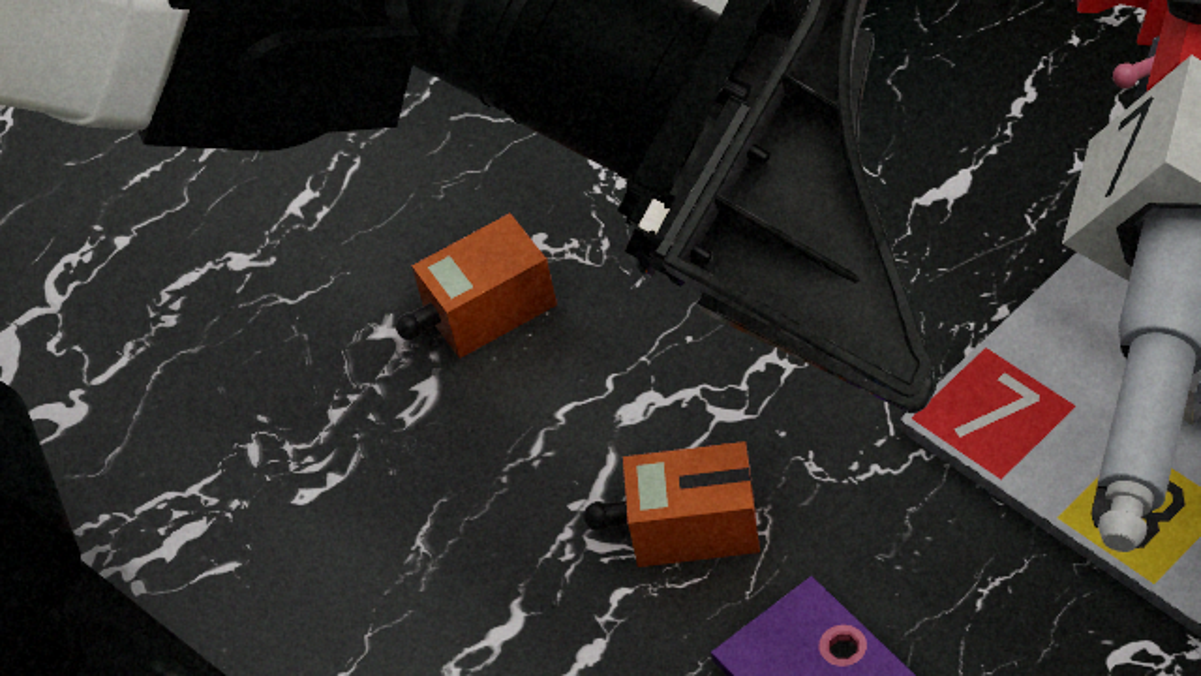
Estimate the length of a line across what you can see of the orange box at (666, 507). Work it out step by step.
Real span ≈ 6.5 cm
Edge pixels: (583, 518), (752, 497)
Apparent span = √((752 − 583)² + (518 − 497)²) = 170 px
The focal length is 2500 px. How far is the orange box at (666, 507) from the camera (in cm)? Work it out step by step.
Depth = focal length × real span ÷ apparent span = 2500 × 6.5 ÷ 170 = 95.6 cm
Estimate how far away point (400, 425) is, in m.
0.988
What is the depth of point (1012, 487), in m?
0.923
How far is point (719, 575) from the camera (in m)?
0.926
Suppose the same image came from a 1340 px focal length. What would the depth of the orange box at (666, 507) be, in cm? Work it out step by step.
Depth = focal length × real span ÷ apparent span = 1340 × 6.5 ÷ 170 = 51.2 cm
